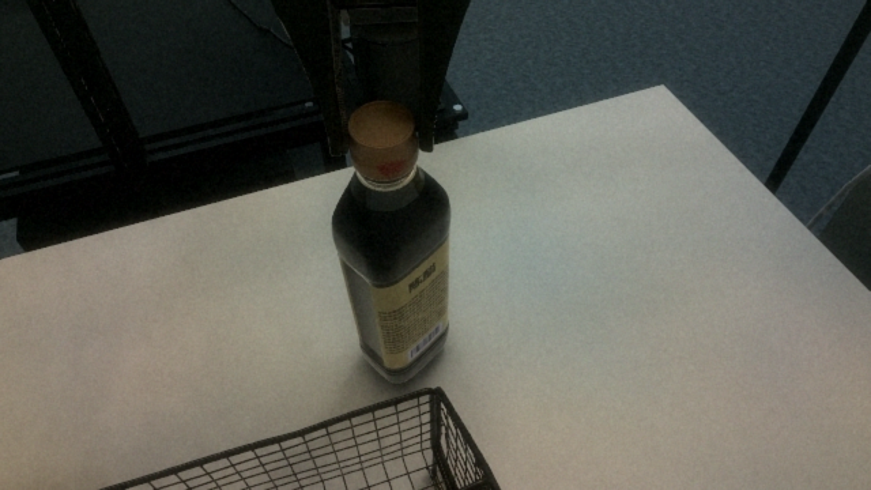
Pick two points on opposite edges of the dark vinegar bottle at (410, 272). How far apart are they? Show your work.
Real size ≈ 6.8 cm
Edges: (342, 272), (448, 272)
Apparent size = 448 − 342 = 106 px
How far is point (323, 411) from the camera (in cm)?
46.4
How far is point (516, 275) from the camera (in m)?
0.544
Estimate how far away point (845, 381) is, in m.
0.479
